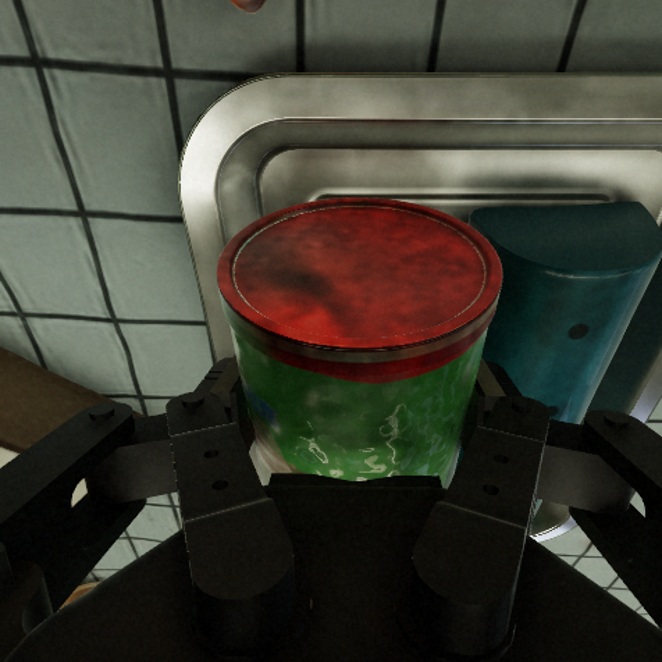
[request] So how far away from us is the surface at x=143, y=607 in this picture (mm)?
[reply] 62 millimetres
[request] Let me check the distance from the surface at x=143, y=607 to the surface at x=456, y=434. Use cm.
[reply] 8.3 centimetres
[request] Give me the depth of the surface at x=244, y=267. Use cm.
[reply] 11.2 centimetres
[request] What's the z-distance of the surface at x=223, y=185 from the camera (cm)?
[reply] 14.5 centimetres
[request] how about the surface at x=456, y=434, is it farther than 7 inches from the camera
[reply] no
